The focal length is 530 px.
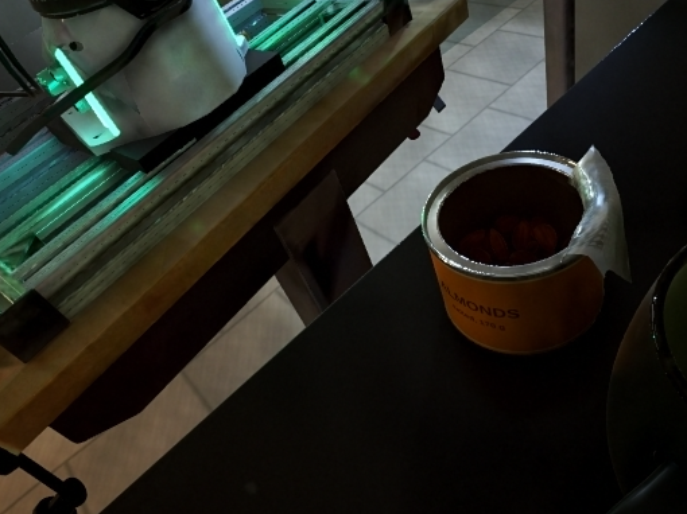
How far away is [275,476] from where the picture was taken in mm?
261

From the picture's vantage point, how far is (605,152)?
343 millimetres

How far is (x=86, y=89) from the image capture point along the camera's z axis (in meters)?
0.410

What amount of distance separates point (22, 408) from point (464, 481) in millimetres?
299

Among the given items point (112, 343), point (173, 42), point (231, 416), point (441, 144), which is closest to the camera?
point (231, 416)

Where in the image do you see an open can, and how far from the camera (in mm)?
(542, 186), 281 mm

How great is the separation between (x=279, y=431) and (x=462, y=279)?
12.4 cm

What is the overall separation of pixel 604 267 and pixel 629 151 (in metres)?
0.164

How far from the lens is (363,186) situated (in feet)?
5.352

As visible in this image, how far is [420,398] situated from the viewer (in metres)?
0.265

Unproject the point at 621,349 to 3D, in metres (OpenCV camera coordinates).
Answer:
(0.086, 0.029, 0.161)

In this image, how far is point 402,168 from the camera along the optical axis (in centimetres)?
163.2

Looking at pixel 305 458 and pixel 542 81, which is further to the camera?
pixel 542 81

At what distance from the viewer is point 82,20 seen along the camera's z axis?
1.343ft

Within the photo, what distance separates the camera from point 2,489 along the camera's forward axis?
49.96 inches

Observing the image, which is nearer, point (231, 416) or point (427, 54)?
point (231, 416)

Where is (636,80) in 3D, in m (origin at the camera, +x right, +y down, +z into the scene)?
(0.217, -0.131, 0.384)

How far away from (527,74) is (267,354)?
1.268 meters
